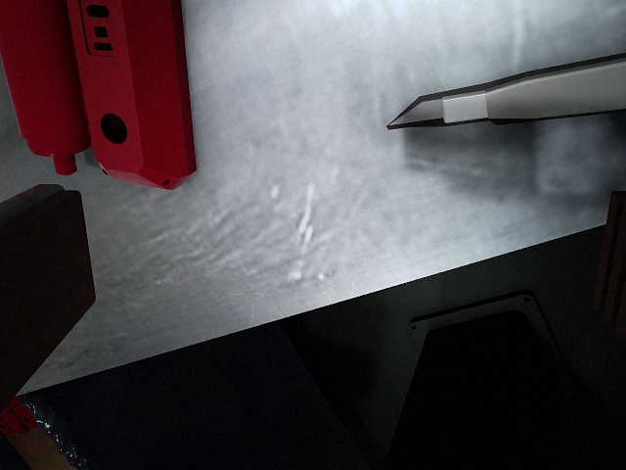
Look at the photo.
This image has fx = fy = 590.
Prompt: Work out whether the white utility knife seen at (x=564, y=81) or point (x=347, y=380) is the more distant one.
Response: point (x=347, y=380)

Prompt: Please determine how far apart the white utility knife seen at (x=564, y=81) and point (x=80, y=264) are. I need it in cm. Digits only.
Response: 14.3

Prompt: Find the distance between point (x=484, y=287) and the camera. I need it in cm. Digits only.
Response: 76.6

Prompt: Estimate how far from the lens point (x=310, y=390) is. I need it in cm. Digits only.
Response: 86.8

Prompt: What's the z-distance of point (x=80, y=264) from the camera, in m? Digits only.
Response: 0.092

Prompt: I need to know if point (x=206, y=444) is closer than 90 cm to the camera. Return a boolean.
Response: true

